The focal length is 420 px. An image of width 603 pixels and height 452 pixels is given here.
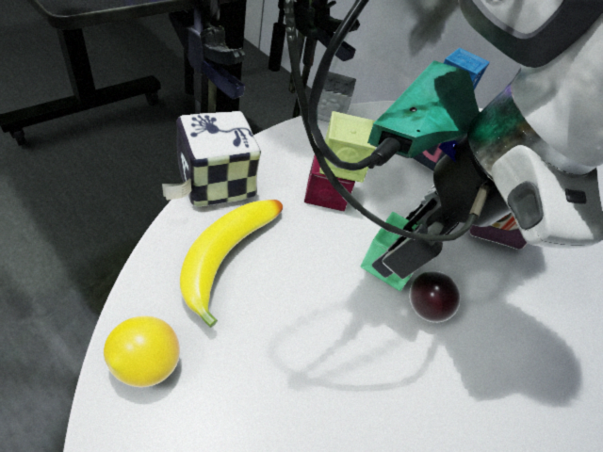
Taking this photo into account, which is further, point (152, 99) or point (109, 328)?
point (152, 99)

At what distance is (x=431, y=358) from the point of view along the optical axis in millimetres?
435

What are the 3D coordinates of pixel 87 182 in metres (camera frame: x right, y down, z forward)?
(-0.742, -0.152, 1.462)

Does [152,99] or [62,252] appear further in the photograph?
[152,99]

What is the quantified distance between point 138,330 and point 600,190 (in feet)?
2.326

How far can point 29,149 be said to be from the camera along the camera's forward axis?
4.973ft

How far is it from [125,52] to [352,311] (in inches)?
78.98

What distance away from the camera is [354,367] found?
1.359 ft

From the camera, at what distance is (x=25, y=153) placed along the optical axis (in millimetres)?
1502

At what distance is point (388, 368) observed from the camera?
0.420 m

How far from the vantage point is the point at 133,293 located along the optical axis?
42.4cm

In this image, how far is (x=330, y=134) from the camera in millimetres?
469

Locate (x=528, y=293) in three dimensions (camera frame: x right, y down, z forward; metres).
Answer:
(0.275, 0.082, 0.513)

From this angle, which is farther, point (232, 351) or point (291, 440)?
point (232, 351)

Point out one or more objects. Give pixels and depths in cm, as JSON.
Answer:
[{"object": "dark red toy plum", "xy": [444, 298], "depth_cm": 42.7}, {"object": "round fruit", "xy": [154, 353], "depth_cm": 34.0}, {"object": "yellow banana", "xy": [195, 268], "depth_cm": 41.7}, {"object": "plush toy cube", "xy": [215, 148], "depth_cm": 46.5}]

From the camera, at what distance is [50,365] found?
1.065 m

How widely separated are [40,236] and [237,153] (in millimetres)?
1109
